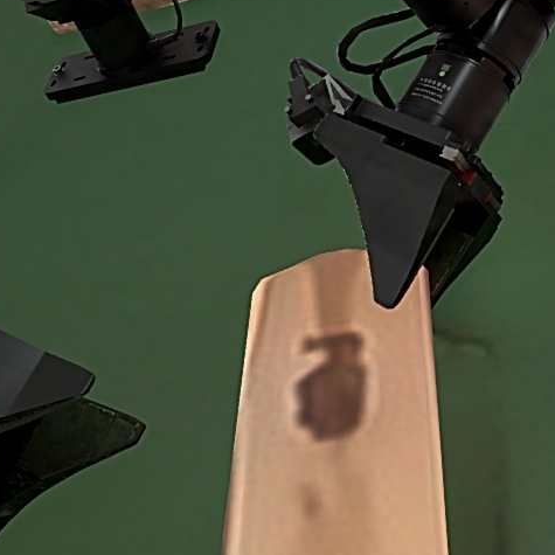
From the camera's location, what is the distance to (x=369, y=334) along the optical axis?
0.420m

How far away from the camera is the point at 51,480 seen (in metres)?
0.425

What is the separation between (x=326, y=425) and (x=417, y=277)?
0.102 m

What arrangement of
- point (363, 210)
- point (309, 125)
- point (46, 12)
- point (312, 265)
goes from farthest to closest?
1. point (46, 12)
2. point (309, 125)
3. point (312, 265)
4. point (363, 210)

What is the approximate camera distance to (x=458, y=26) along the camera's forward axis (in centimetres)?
42.7

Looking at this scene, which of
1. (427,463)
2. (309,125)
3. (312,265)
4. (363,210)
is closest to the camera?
(427,463)

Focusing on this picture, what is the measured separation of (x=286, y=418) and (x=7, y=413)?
0.466 feet

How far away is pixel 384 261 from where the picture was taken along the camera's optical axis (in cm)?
42.9

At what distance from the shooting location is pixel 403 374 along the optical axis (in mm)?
398

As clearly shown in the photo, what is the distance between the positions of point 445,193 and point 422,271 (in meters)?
0.053

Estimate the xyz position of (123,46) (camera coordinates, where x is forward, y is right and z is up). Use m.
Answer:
(0.759, -0.158, 0.237)

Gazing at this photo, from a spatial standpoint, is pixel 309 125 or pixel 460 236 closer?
pixel 460 236

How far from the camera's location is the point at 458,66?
1.444 ft

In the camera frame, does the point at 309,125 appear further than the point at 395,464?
Yes

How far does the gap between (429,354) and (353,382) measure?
0.043 metres

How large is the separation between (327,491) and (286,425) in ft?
0.147

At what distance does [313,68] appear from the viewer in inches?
21.70

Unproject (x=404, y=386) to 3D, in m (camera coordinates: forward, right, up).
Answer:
(0.393, 0.066, -0.056)

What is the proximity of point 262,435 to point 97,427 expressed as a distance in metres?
0.096

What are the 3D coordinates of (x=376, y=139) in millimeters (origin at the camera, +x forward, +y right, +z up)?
(437, 58, 81)

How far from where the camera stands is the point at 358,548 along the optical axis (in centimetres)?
35.0

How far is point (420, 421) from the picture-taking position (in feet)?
1.243

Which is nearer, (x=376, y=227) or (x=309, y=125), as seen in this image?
(x=376, y=227)
